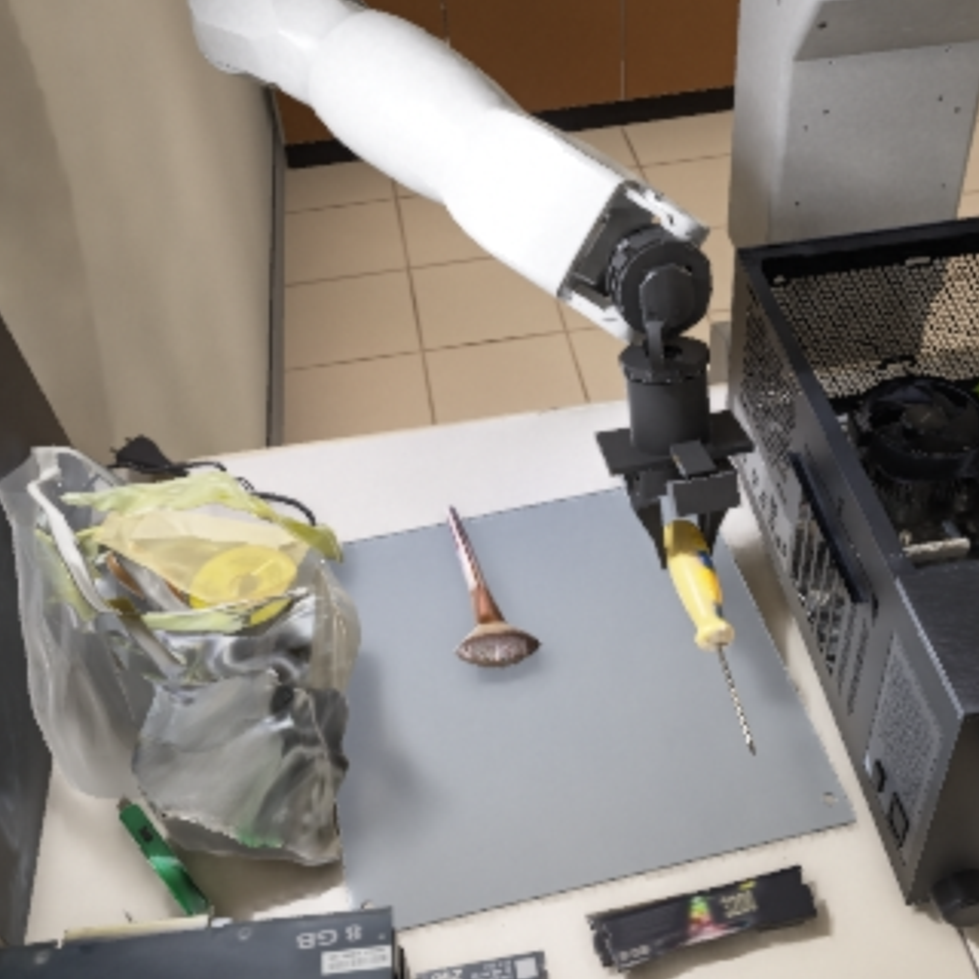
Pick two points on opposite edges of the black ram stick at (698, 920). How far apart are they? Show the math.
Real size: about 13.1 cm
Edges: (606, 946), (810, 889)
Size in pixels = sqrt((810 - 606)^2 + (946 - 889)^2) = 212 px
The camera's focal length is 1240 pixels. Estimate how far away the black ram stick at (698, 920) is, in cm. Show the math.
Depth = focal length * real size / size in pixels = 1240 * 13.1 / 212 = 76.6 cm
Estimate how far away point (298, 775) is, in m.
0.794
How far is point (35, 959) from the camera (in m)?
0.721
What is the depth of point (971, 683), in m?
0.641
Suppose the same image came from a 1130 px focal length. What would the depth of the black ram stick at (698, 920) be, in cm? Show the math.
Depth = focal length * real size / size in pixels = 1130 * 13.1 / 212 = 69.8 cm
